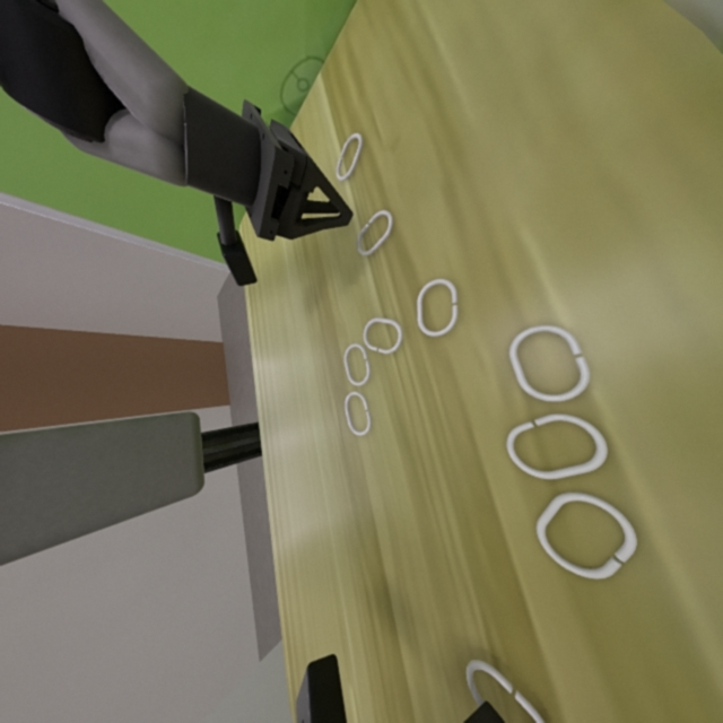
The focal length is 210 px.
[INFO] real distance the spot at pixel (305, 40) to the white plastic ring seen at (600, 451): 61 centimetres
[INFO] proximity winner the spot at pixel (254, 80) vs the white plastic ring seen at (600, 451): the white plastic ring seen at (600, 451)
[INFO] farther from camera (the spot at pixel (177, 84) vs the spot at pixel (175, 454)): the spot at pixel (175, 454)
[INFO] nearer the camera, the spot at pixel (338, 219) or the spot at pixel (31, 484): the spot at pixel (338, 219)
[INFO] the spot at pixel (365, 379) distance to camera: 26 centimetres
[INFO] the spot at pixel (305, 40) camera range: 32 centimetres
